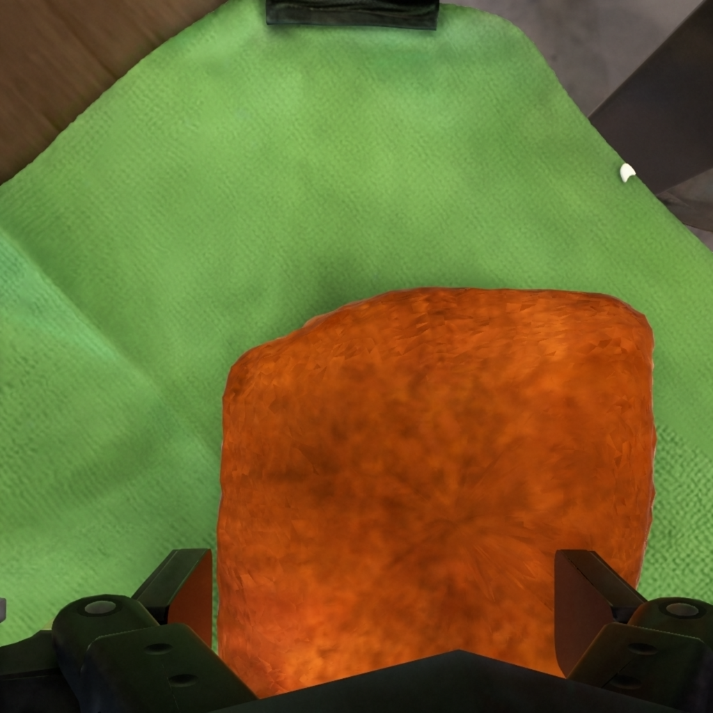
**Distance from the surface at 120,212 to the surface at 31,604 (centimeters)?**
11.9cm

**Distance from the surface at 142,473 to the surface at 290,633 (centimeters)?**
7.9cm

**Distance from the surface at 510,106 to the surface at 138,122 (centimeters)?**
10.8cm

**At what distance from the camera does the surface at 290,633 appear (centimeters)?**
18.8cm

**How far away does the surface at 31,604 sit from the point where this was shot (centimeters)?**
25.0cm

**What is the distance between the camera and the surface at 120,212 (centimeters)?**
24.6cm

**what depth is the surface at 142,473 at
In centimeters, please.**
24.5cm

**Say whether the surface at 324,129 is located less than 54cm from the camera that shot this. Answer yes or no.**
Yes

